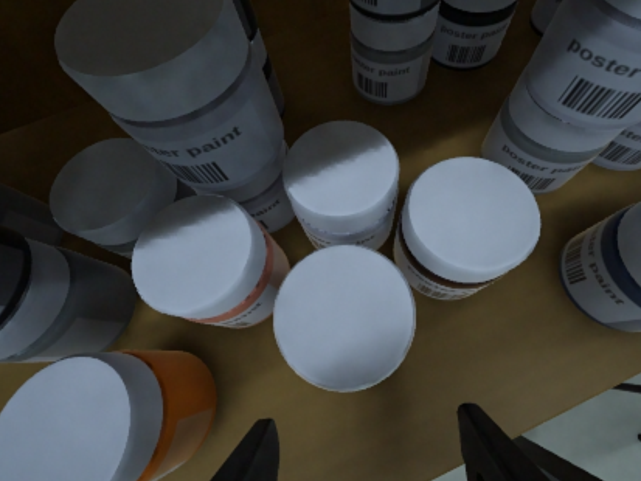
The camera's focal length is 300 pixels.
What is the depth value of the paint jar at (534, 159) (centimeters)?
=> 12.5 cm
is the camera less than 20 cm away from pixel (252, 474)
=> Yes
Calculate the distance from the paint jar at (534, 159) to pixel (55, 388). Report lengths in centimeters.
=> 19.8 cm
